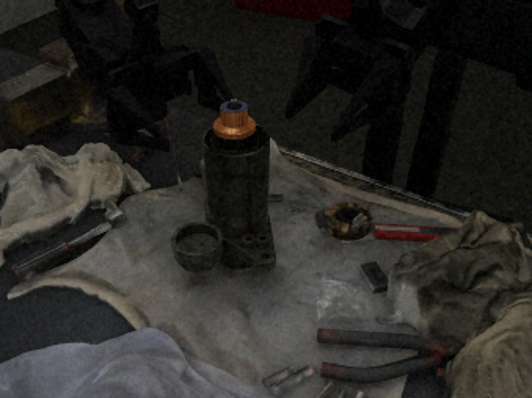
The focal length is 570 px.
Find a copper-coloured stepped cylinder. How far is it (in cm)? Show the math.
Pixel: (244, 137)
Edge pixels: (234, 99), (234, 155)
Apparent span = 155 − 99 = 56 px
Actual span ≈ 4.9 cm
Distance = focal length × actual span ÷ apparent span = 570 × 4.9 ÷ 56 = 49.9 cm
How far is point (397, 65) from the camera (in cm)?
51.5
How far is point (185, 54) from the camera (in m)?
0.609
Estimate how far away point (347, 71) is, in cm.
58.1
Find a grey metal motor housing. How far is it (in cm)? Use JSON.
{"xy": [240, 231], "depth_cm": 55.6}
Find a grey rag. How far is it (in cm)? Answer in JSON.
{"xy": [502, 285], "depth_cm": 48.8}
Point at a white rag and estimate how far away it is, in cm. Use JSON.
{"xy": [36, 191], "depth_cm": 65.0}
